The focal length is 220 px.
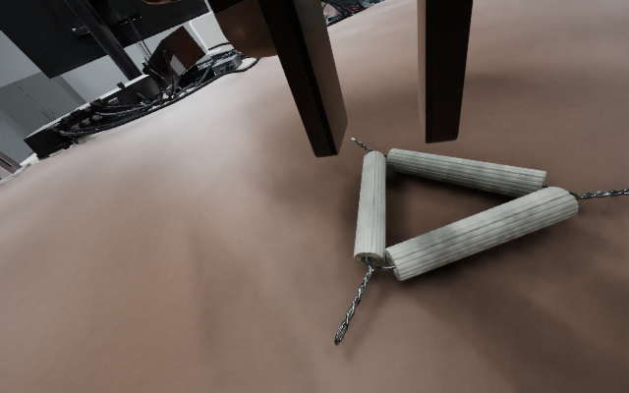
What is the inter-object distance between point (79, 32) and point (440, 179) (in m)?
1.013

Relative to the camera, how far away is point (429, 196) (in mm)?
94

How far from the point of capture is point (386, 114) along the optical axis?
0.509ft

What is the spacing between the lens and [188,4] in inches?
26.09

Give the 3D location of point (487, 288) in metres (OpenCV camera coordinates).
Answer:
(0.050, 0.027, 0.064)

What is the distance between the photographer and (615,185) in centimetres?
7.4

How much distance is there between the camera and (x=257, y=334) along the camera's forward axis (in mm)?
74

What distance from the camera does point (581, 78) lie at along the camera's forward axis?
0.120m

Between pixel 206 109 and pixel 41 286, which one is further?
pixel 206 109

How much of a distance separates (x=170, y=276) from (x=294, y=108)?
6.95 inches

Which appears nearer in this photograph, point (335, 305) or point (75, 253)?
point (335, 305)

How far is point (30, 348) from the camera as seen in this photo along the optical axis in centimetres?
10.0

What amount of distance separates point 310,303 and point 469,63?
0.695ft

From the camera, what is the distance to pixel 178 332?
3.28 inches

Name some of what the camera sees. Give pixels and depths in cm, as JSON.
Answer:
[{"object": "white clay triangle", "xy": [517, 219], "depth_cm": 6.4}]

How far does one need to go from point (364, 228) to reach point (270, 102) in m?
0.227

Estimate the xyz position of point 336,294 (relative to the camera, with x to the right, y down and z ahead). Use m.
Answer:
(0.008, 0.034, 0.076)
